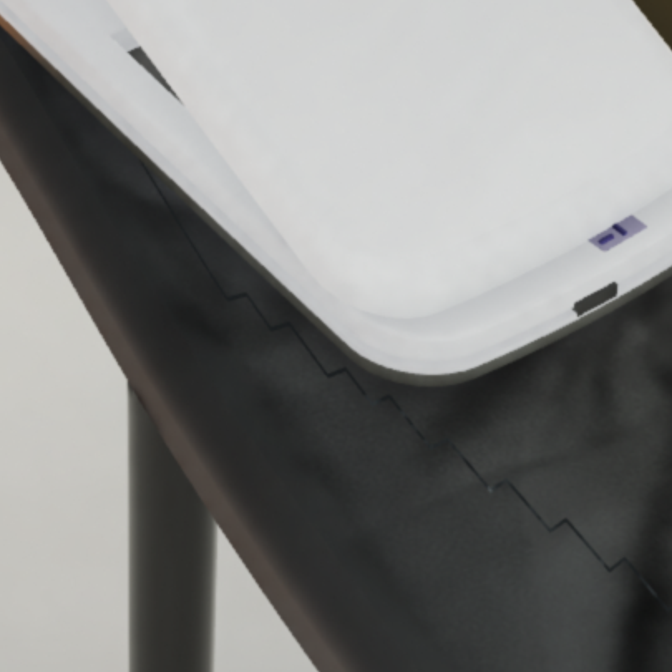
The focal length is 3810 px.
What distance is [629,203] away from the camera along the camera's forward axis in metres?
0.512

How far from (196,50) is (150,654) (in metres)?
0.457

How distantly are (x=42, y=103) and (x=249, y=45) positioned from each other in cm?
4.8

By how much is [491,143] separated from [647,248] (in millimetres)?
26

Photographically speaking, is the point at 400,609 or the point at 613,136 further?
the point at 613,136

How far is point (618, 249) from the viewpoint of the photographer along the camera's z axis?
1.677 ft

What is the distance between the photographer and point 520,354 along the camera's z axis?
19.96 inches

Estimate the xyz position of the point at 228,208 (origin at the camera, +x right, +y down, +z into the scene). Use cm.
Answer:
(-1.5, -1.7, 51.9)

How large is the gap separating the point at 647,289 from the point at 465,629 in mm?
65

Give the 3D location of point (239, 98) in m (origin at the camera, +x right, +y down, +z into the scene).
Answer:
(-0.013, -0.031, 0.503)

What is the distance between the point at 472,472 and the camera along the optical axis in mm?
494

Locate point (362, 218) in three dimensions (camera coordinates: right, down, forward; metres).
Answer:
(0.003, -0.015, 0.498)

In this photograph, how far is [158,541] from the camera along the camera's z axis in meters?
0.911

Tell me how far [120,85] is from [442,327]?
6.4cm

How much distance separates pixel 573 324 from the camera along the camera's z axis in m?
0.510

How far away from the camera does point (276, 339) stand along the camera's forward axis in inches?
20.11

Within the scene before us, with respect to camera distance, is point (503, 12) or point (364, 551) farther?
point (503, 12)

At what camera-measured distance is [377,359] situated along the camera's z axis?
503 millimetres

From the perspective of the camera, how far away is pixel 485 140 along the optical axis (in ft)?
1.666
